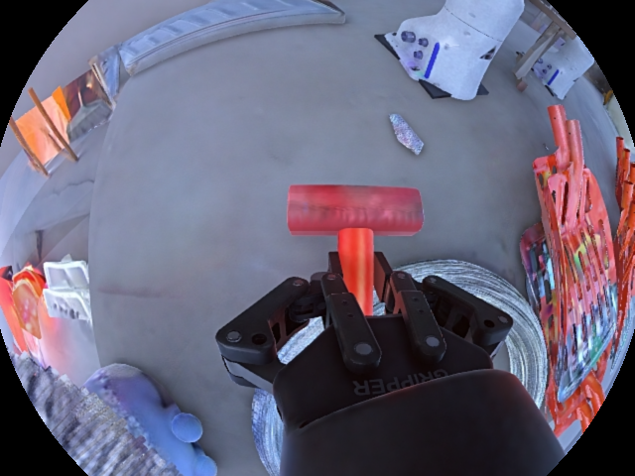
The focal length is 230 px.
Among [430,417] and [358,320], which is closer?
[430,417]

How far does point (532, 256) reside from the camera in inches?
9.51

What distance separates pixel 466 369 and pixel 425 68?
433mm

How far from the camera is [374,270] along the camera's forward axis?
0.516 ft

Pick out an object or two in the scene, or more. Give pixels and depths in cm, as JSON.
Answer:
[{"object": "pale blue-grey ribbed slab", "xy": [178, 34], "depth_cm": 31.6}, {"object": "small wooden stool", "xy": [519, 80], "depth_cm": 30.9}, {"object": "speckled lavender shard", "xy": [404, 135], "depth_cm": 27.5}]

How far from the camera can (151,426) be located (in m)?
0.150

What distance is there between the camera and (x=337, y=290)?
0.355 ft

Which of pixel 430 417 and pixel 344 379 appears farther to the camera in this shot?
pixel 344 379

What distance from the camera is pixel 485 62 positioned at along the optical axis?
8.52 inches

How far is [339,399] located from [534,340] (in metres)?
0.321

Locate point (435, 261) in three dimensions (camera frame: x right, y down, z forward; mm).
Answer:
(131, 26, 229)

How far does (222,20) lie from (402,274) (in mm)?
615

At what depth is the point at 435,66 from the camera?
10.42 inches

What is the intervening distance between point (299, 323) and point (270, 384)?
0.052 metres

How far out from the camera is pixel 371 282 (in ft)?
0.505

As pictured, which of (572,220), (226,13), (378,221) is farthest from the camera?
(226,13)

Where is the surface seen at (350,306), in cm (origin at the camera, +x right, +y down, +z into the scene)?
(1.3, 2.8, 8.9)

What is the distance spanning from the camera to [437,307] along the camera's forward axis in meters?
0.121
